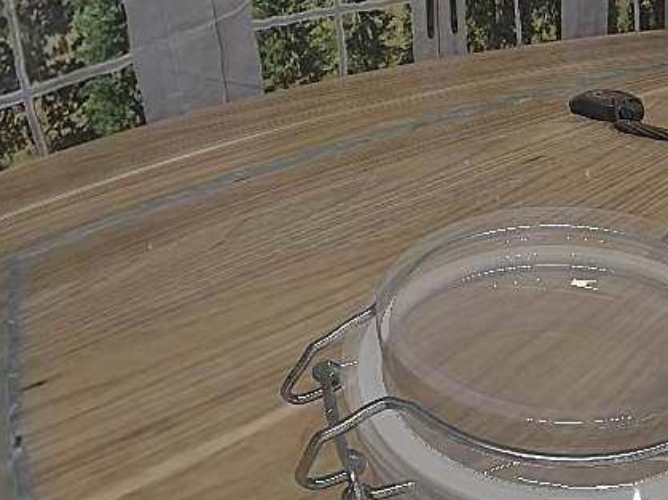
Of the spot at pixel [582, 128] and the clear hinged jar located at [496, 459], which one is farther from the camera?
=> spot at pixel [582, 128]
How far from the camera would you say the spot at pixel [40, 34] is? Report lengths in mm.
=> 537
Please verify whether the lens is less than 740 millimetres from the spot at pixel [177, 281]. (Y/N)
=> Y.
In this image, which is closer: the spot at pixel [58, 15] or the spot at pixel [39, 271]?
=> spot at pixel [39, 271]
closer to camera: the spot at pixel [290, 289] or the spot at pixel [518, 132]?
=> spot at pixel [290, 289]
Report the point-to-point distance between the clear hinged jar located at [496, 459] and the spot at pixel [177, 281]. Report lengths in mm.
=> 254
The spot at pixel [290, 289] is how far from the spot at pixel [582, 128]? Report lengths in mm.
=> 308
